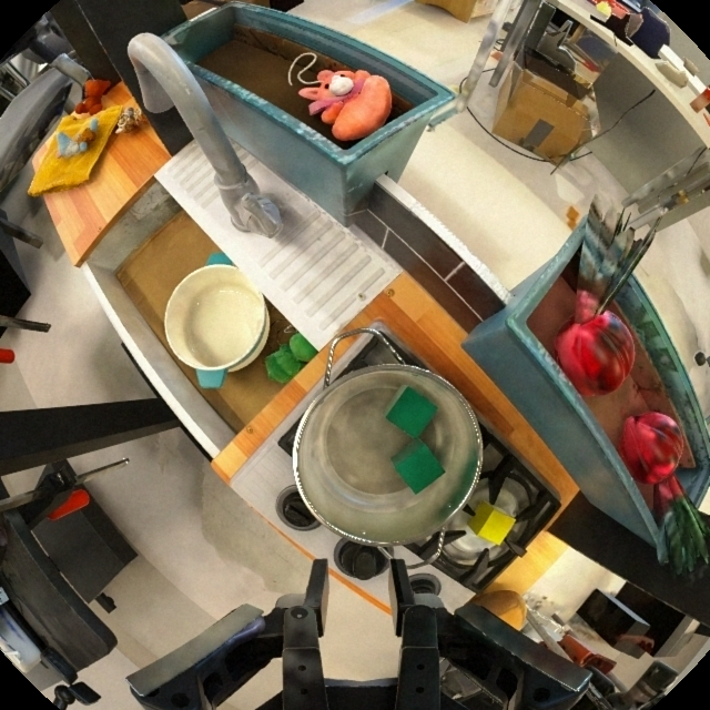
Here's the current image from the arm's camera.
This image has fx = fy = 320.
Operator: Which is closer to the camera if you compare the yellow cube at pixel <488, 515> and point <602, 413>?
Robot: point <602, 413>
Operator: How far is the red vegetable at pixel <580, 340> from where the picture was taken?
Robot: about 0.144 metres
Operator: Does the camera see point <426, 648> from a shorter distance than the plush toy at pixel <84, 138>? Reply YES or NO.
Robot: YES
Operator: Let me know whether point <333, 111> is farther from the camera than 0.08 metres. Reply YES or NO.
Robot: YES
